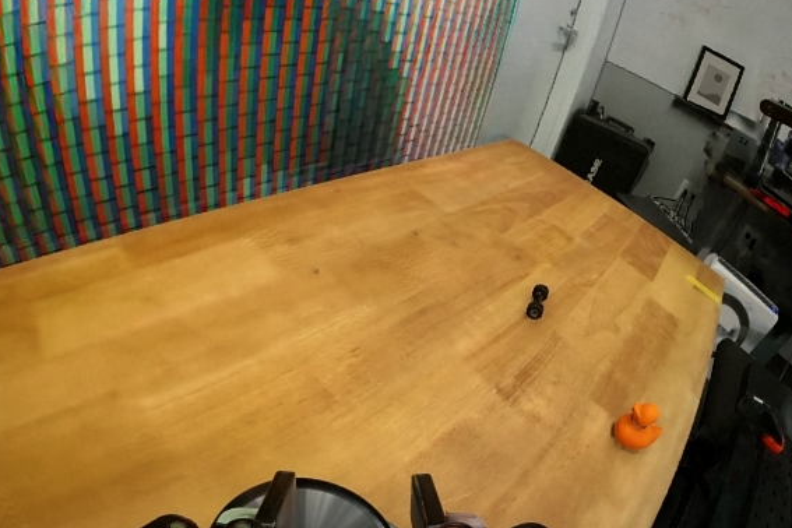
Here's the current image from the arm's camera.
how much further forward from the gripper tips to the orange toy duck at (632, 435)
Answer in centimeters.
18.3 cm.
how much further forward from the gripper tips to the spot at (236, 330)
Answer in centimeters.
23.3 cm.
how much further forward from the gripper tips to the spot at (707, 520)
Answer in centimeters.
12.2 cm.
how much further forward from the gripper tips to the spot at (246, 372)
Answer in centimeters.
20.2 cm.
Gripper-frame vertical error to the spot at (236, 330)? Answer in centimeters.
Up 2.5 cm.
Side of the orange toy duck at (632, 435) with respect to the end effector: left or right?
Right.
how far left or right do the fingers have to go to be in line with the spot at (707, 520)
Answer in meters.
Right 0.351 m.
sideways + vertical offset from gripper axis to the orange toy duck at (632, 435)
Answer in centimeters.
Right 26.4 cm, down 9.0 cm.
